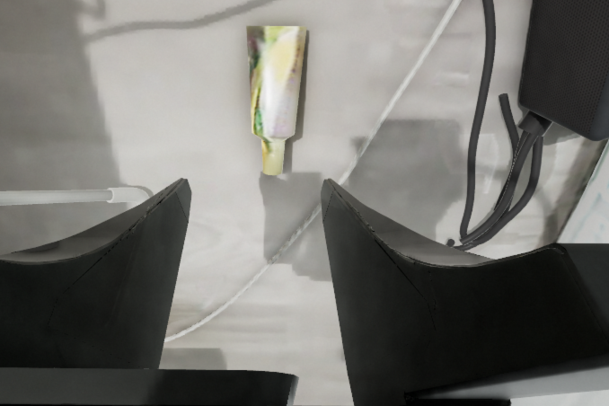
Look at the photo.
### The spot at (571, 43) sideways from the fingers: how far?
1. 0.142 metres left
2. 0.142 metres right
2.

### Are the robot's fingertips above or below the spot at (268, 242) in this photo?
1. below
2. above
2.

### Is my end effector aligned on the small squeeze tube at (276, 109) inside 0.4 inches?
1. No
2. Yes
1.

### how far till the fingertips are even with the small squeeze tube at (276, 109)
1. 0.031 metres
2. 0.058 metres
2.

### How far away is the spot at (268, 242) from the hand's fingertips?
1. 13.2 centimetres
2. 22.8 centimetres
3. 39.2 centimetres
1.

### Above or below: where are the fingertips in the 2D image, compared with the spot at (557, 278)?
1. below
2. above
2.

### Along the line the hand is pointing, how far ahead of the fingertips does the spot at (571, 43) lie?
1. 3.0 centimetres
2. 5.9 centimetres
2.

